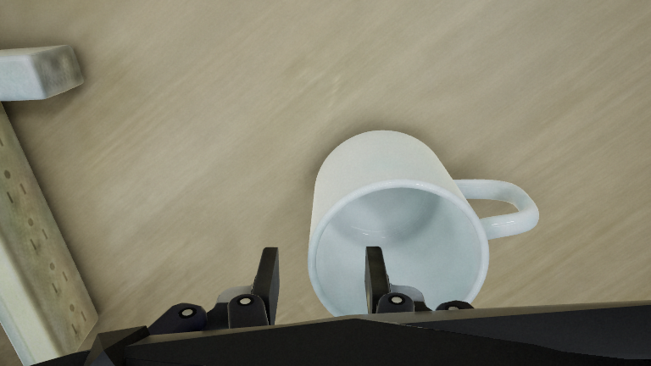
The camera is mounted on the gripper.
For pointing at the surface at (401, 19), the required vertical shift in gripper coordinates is up.
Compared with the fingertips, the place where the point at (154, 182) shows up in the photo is higher.
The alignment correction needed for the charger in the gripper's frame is 0.142 m to the left and 0.075 m up.
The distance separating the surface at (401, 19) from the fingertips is 0.138 m.
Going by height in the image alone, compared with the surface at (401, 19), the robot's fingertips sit lower.
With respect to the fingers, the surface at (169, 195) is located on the left.
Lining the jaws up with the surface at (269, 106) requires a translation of 0.030 m to the left and 0.052 m up.
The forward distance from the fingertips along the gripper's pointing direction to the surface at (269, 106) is 0.087 m.
